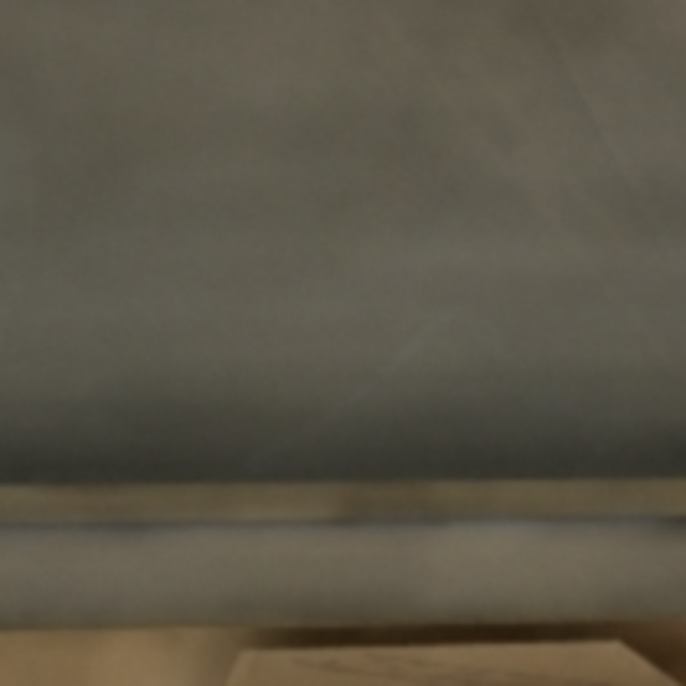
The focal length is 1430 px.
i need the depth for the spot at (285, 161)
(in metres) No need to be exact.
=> ~0.12m
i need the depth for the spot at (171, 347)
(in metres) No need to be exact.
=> ~0.12m
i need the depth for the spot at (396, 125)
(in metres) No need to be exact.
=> ~0.12m
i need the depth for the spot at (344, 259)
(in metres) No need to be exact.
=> ~0.12m
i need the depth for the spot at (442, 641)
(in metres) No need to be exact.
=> ~0.11m
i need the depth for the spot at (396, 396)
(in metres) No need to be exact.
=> ~0.12m
